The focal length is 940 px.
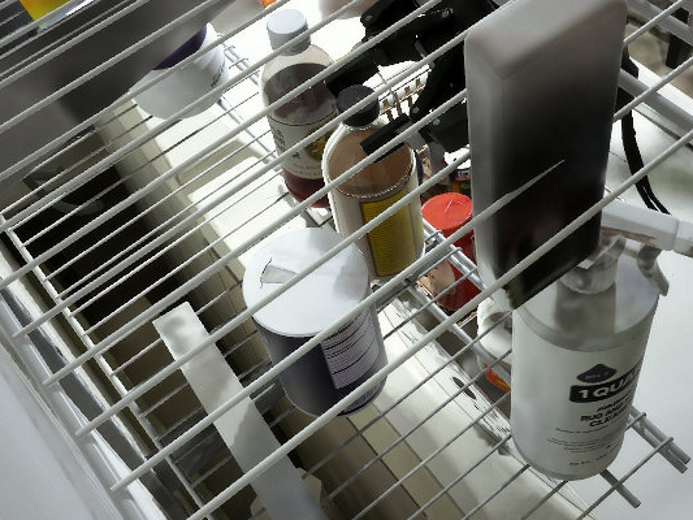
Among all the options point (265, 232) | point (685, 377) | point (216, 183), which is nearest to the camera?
point (265, 232)

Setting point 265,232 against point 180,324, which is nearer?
point 265,232

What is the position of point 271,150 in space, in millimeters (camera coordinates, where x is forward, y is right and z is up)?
(889, -71, 104)

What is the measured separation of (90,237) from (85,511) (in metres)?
2.256

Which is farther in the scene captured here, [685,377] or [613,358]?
[685,377]

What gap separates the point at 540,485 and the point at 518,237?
0.540 m

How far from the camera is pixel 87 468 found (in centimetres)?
39.6

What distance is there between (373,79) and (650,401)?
598 mm

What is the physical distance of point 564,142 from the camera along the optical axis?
344mm

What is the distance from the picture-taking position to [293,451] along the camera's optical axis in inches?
80.14

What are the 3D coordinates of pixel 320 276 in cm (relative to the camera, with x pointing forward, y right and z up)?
(63.0, -1.7, -1.1)

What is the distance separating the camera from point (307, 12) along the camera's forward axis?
1.457m

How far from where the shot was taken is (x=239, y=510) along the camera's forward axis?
193.5 cm

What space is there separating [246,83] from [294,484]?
2.774 feet

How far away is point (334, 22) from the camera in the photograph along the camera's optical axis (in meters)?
1.434

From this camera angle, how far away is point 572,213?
386 millimetres

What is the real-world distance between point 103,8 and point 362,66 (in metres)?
0.245

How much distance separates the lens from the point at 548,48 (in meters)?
0.303

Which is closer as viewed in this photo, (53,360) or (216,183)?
(53,360)

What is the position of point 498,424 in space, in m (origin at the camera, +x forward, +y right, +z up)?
(0.925, 0.150, -0.162)

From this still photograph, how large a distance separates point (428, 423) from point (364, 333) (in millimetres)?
258

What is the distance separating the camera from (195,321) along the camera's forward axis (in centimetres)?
74.8

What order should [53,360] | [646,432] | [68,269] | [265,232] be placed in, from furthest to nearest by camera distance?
[68,269] → [646,432] → [53,360] → [265,232]
